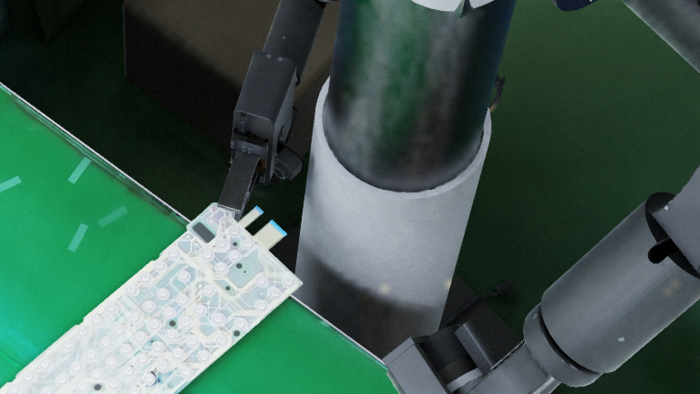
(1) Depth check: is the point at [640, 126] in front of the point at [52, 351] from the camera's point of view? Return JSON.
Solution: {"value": false}
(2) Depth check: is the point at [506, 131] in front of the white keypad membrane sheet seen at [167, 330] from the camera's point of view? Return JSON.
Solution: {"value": false}
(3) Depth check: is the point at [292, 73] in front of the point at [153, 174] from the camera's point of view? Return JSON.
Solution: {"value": true}
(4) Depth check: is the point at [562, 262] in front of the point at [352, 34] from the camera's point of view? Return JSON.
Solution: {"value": false}
